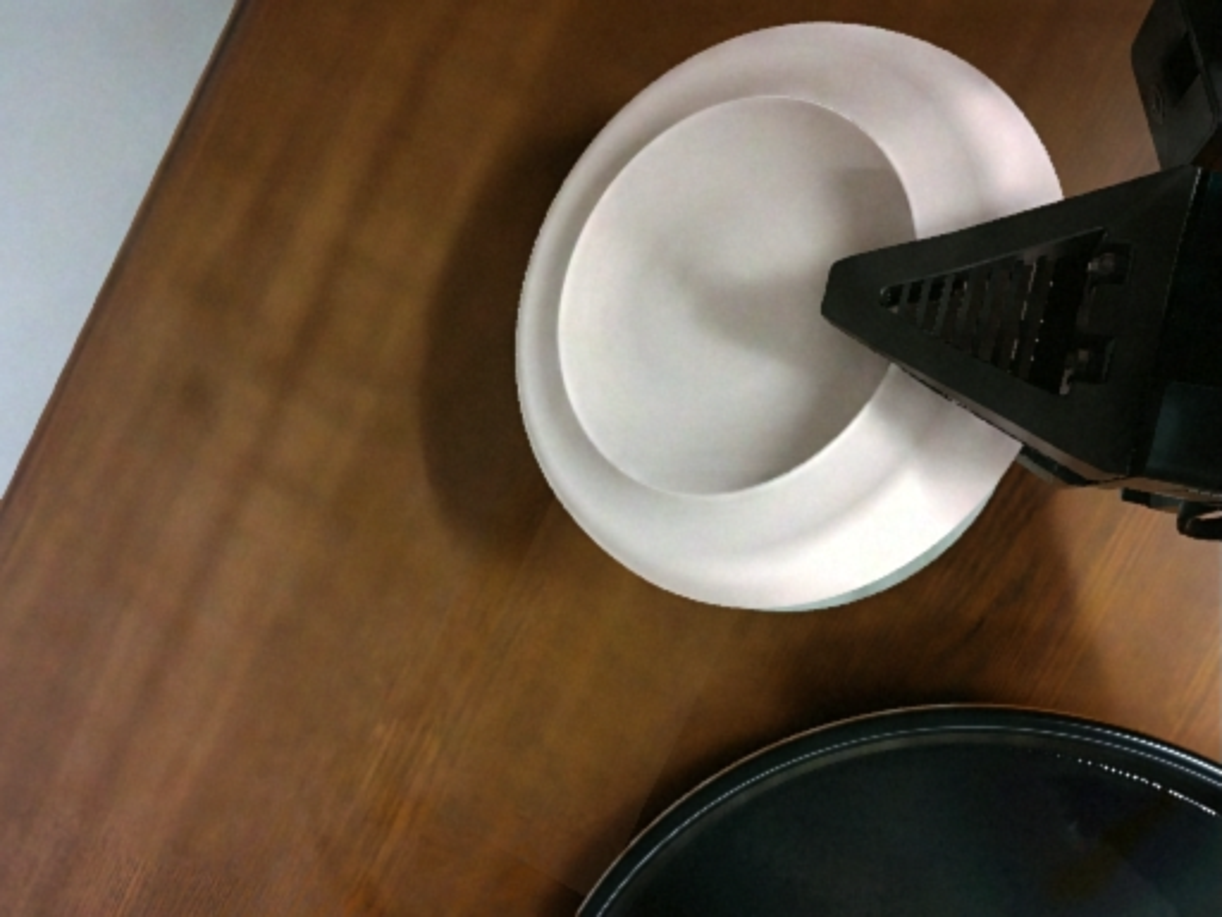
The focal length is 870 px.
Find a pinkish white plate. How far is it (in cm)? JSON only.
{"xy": [624, 287], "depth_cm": 28.2}
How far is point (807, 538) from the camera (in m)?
0.232
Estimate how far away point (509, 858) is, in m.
0.366
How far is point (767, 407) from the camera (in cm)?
24.5
